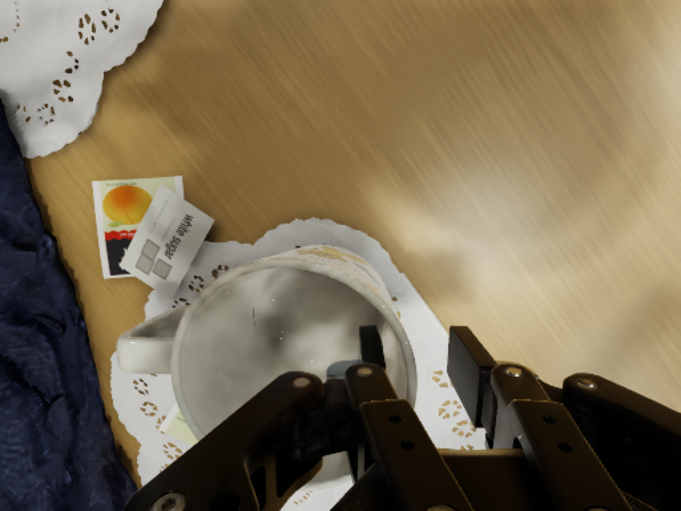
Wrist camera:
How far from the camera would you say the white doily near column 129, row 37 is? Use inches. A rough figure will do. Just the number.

9

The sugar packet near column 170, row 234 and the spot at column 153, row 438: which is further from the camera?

spot at column 153, row 438

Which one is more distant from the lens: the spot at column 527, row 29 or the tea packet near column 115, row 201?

tea packet near column 115, row 201

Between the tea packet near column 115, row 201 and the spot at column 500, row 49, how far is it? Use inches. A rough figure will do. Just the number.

9

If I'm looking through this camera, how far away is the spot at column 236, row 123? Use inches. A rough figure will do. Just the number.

9

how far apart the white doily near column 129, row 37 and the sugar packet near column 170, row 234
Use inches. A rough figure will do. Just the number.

4

